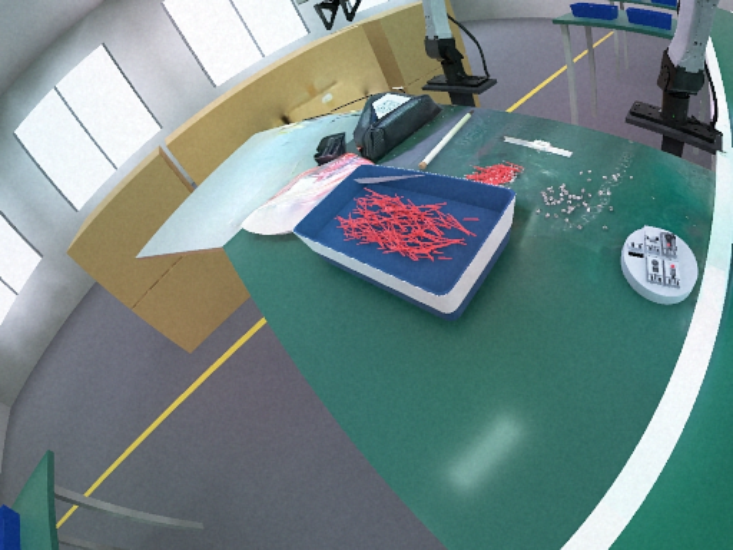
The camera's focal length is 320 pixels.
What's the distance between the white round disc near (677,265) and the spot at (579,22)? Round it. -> Approximately 1.63 meters.
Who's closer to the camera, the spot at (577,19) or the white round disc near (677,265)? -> It's the white round disc near (677,265).
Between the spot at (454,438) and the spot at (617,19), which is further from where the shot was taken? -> The farther one is the spot at (617,19).
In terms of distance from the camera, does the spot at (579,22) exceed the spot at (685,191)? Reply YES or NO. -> YES
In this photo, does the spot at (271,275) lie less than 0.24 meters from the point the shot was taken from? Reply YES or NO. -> NO
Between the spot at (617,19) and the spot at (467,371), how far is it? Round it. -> I get 1.96 meters.
